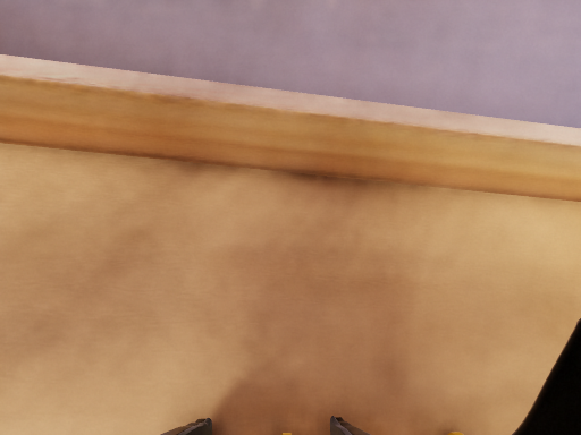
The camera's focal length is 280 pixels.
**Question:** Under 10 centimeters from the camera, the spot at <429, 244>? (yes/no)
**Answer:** No

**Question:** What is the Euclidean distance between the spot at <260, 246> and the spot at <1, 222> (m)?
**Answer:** Estimated: 0.132 meters.

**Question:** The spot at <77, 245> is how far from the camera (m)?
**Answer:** It's about 0.142 meters away.

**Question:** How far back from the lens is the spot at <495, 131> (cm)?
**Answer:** 14.9 centimeters or so.

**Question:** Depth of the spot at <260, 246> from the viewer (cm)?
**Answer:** Close to 15.4 centimeters.

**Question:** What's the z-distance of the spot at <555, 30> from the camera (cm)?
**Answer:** Depth: 16.7 centimeters.

